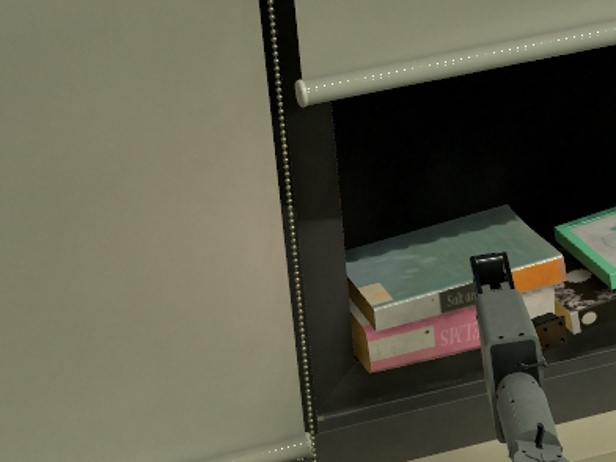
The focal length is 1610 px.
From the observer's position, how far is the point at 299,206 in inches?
59.87

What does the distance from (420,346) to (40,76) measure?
0.506m

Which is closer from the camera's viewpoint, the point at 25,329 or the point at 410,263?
the point at 25,329

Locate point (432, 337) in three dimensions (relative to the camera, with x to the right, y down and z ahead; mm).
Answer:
(122, 104, 1574)

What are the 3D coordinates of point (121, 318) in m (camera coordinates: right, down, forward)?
(-0.158, 0.074, 1.358)

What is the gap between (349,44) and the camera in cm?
133.2

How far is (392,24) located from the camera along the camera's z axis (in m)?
1.337

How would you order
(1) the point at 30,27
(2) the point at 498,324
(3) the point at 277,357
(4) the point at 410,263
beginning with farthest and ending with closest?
1. (4) the point at 410,263
2. (3) the point at 277,357
3. (2) the point at 498,324
4. (1) the point at 30,27

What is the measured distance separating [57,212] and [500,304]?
0.381m

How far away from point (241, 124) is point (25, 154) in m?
0.178

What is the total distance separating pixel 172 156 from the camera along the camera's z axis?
1.318 m

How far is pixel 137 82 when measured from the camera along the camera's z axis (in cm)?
128.6

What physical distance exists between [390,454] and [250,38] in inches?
20.26

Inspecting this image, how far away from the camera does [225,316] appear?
4.552 feet

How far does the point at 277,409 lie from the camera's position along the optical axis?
1.438 meters

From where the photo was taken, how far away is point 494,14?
1362 mm

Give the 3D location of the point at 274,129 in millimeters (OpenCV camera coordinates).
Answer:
(-31, -92, 1452)

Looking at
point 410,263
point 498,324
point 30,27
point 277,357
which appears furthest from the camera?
point 410,263

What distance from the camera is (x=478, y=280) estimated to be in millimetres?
1416

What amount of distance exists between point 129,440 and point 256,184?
10.06 inches

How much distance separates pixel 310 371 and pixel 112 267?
0.964ft

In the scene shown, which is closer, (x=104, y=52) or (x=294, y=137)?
(x=104, y=52)

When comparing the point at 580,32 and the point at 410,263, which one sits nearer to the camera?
the point at 580,32
